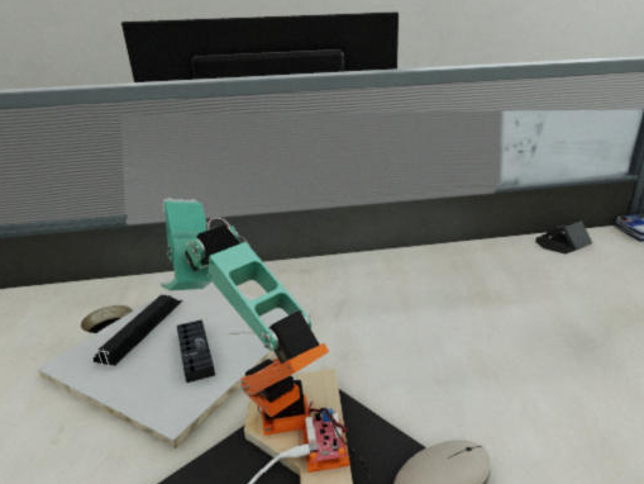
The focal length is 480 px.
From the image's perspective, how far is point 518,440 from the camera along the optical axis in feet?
1.747

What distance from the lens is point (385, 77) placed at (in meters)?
0.841

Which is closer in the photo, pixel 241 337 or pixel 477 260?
pixel 241 337

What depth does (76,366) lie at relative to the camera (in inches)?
26.46

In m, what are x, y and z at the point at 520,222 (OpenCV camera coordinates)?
(0.421, -0.041, 1.006)

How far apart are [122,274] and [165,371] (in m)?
0.349

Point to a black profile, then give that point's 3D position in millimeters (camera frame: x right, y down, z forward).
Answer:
[156, 316], at (-259, 117, 760)

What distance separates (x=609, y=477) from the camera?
48.3 cm

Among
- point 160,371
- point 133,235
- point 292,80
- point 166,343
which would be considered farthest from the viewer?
point 133,235

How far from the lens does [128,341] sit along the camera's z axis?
70.2 centimetres

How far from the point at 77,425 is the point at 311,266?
0.477m

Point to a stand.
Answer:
(561, 241)

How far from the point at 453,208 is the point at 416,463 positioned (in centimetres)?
60.7

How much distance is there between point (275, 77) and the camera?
823 millimetres

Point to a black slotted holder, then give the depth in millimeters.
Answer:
(203,368), 628 millimeters

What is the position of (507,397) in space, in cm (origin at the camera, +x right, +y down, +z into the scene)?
(23.7, 19.7, 59.4)

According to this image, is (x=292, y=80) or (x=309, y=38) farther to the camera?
(x=309, y=38)

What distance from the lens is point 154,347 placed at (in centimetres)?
70.2

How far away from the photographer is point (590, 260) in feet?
2.969

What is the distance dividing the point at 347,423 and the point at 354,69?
0.746 metres

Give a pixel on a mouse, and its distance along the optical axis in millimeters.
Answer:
(452, 471), 451 millimeters
